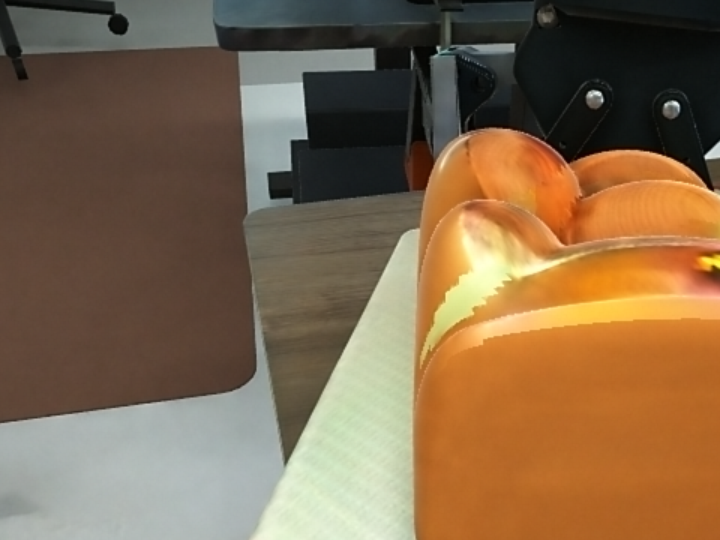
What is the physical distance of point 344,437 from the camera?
0.696ft

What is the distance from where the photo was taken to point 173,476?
1.262 m

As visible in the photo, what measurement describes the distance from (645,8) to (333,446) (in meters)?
0.155

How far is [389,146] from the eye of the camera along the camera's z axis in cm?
158.8

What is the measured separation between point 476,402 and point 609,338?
0.027 meters

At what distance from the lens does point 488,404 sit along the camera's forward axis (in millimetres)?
143

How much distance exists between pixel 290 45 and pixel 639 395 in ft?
1.651

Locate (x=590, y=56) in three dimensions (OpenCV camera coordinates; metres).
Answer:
(0.078, -0.071, 0.264)

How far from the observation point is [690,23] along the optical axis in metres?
0.232

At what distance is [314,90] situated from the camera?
1.614 metres

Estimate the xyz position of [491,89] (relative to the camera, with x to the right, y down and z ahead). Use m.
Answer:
(0.046, -0.062, 0.277)

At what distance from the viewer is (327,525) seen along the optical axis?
0.620 feet

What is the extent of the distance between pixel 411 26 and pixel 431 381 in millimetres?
489

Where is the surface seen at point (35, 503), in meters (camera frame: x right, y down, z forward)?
(-0.476, 0.353, 1.240)

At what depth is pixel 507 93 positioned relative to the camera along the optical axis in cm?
159.4

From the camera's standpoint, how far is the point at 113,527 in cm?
119.1
